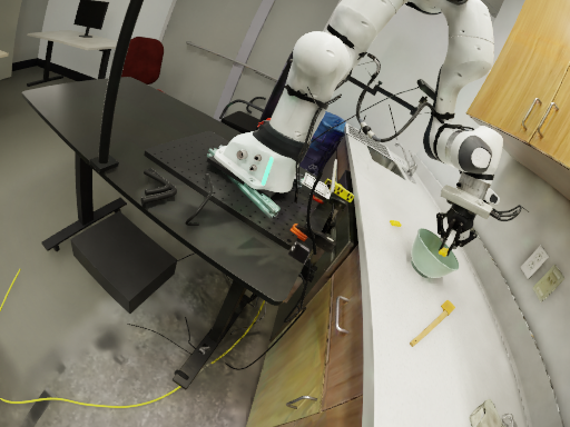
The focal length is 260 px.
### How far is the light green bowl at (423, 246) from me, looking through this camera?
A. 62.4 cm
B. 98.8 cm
A

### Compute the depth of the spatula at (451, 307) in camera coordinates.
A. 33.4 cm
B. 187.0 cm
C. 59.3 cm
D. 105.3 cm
C

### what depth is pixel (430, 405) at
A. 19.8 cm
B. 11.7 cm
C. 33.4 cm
C

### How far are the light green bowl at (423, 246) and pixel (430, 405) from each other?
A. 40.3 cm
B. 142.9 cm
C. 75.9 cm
A

